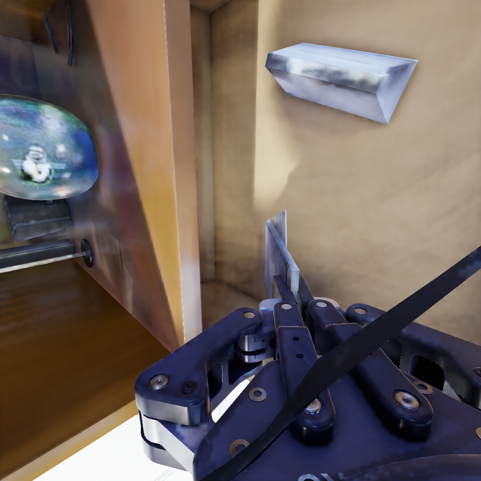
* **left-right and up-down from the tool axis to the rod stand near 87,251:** 23.8 centimetres left, 4.1 centimetres down
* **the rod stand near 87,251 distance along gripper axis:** 21.6 centimetres
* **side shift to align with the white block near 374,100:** 5.6 centimetres right
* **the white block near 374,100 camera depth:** 16.8 centimetres
